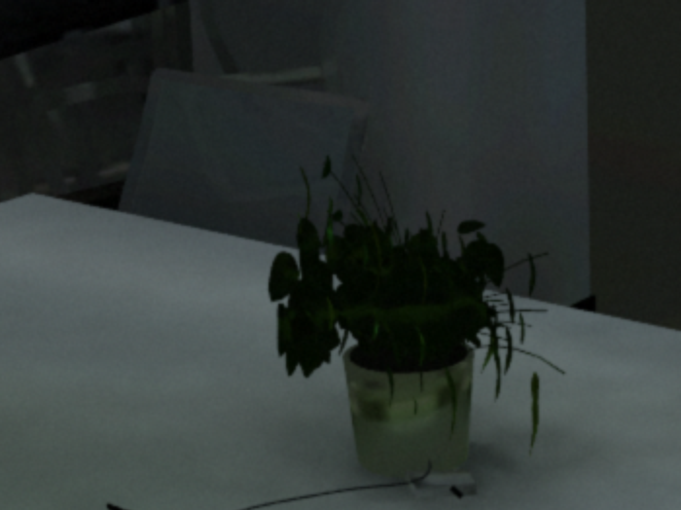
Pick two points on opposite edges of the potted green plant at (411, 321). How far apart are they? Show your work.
True size ≈ 26.7 cm
Edges: (359, 462), (445, 233)
Size in the image = sqrt((445 - 359)^2 + (462 - 233)^2) = 245 px
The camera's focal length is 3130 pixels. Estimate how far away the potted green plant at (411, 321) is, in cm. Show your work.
Distance = focal length * true size / size in the image = 3130 * 26.7 / 245 = 341.1 cm
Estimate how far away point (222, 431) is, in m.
3.55
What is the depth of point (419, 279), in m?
3.33
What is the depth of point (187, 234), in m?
4.29
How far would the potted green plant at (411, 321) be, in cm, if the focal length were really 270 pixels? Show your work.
Distance = focal length * true size / size in the image = 270 * 26.7 / 245 = 29.4 cm
